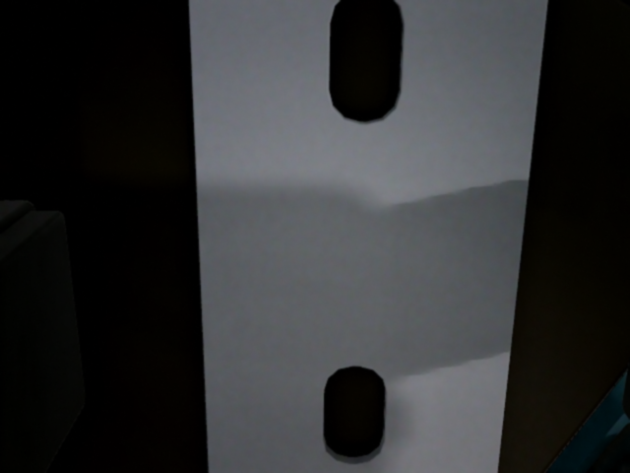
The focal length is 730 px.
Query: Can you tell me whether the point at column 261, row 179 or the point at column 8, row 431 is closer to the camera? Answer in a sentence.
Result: Measured from the camera, the closer of the point at column 261, row 179 and the point at column 8, row 431 is the point at column 8, row 431.
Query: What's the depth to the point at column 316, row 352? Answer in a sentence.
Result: The point at column 316, row 352 has a depth from the camera of 101mm.
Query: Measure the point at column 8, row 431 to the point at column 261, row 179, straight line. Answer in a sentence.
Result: The point at column 8, row 431 and the point at column 261, row 179 are 44mm apart.
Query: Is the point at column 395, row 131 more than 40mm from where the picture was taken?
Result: yes
